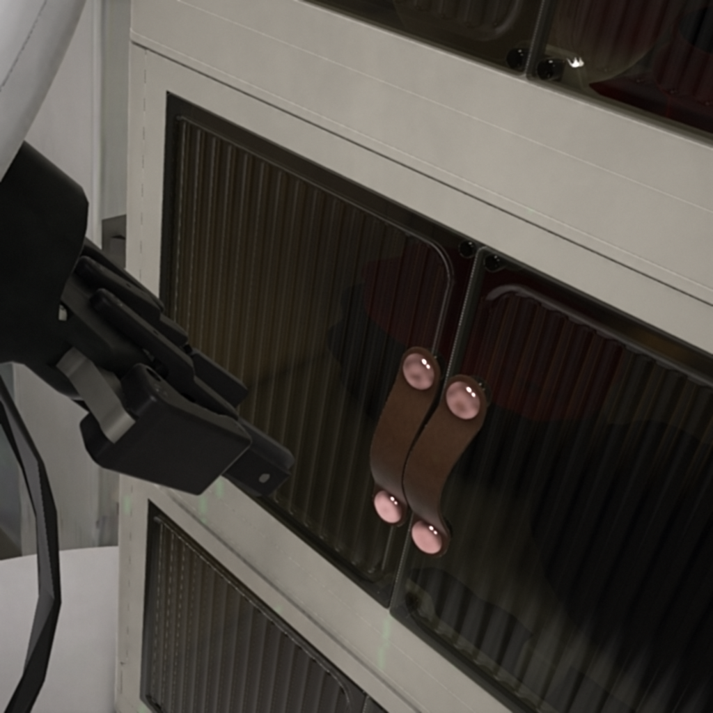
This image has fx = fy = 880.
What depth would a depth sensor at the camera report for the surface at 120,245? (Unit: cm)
~85.0cm.
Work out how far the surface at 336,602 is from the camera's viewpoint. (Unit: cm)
~47.0cm.
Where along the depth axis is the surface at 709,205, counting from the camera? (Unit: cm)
~27.2cm.
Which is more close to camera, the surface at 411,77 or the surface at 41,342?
The surface at 41,342.
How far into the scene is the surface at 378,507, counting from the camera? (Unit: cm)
~41.5cm.
